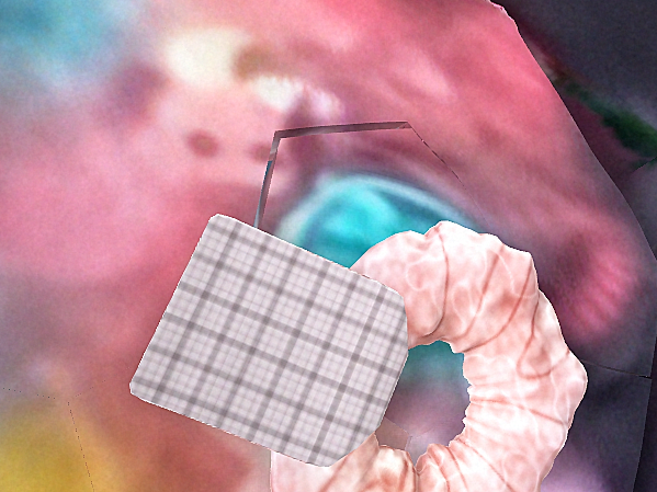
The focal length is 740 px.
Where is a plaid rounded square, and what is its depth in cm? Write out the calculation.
Pixel: (315, 325)
Opposite edges: (175, 290), (549, 472)
Size in the image = sqrt((549 - 175)**2 + (472 - 290)**2) = 416 px
Physical size ~ 9.7 cm
Distance = focal length * physical size / size in the image = 740 * 9.7 / 416 = 17.3 cm
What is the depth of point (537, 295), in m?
0.19
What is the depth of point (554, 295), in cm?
21.5
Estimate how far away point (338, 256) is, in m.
0.18
